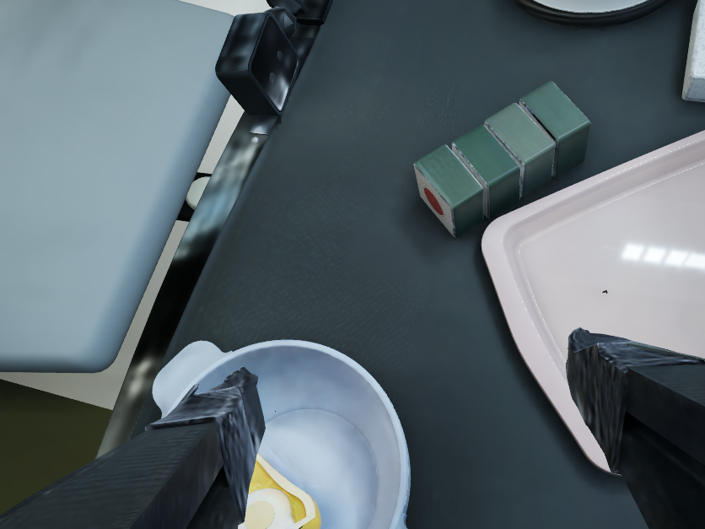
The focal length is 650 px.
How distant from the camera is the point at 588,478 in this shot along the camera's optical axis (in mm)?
306

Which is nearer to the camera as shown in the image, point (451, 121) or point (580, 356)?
point (580, 356)

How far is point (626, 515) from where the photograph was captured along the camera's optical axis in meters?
0.296

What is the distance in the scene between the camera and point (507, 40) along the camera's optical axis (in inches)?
16.95

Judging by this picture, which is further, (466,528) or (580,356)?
(466,528)

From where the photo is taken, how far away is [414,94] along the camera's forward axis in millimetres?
428

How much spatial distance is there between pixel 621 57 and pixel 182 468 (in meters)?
0.401

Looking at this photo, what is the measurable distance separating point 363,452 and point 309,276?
0.109 meters

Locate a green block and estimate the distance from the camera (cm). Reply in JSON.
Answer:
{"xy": [454, 199], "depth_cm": 34.4}

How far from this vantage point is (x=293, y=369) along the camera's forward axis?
1.090 ft

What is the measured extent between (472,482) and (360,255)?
0.467ft

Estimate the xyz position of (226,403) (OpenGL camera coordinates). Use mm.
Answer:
(-23, -26, -121)

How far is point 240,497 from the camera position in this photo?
122 millimetres

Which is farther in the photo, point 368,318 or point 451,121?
point 451,121

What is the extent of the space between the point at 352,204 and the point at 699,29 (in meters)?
0.228

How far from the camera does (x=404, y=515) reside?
0.870 ft

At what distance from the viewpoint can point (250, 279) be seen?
39.3cm

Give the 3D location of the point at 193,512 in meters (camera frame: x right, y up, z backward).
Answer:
(-0.024, -0.037, -0.097)
